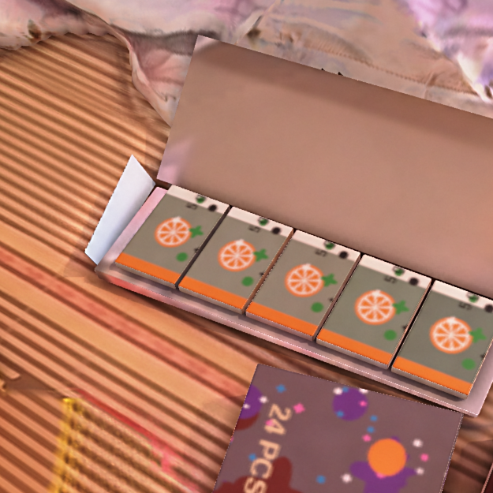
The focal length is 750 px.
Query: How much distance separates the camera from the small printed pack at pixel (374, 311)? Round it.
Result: 49 centimeters.
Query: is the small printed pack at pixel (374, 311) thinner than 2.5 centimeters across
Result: No.
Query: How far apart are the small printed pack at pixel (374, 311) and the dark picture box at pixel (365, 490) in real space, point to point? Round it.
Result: 13 centimeters.
